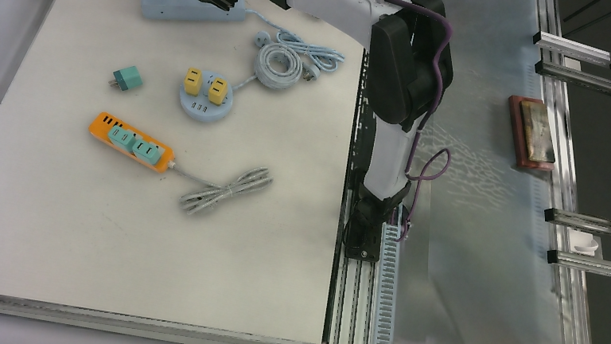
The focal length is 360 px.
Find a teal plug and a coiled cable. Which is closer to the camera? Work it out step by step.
Teal plug: at (153, 154), depth ≈ 64.9 cm
Coiled cable: at (264, 56), depth ≈ 79.9 cm
Compare the depths: 64.9 < 79.9
Answer: teal plug
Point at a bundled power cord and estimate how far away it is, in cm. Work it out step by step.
Pixel: (314, 49)
Edge pixels: (276, 33), (338, 64)
Span in pixels = sqrt((338 - 276)^2 + (64 - 33)^2) = 69 px
True span ≈ 16.4 cm
Distance = focal length * true span / span in pixels = 360 * 16.4 / 69 = 85.6 cm
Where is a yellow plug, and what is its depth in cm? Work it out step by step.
Pixel: (195, 83)
Edge pixels: (189, 95), (197, 69)
Span in pixels = sqrt((197 - 189)^2 + (95 - 69)^2) = 27 px
True span ≈ 5.7 cm
Distance = focal length * true span / span in pixels = 360 * 5.7 / 27 = 76.0 cm
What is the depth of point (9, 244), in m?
0.627
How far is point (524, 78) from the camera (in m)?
0.994
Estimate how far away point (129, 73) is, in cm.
72.2
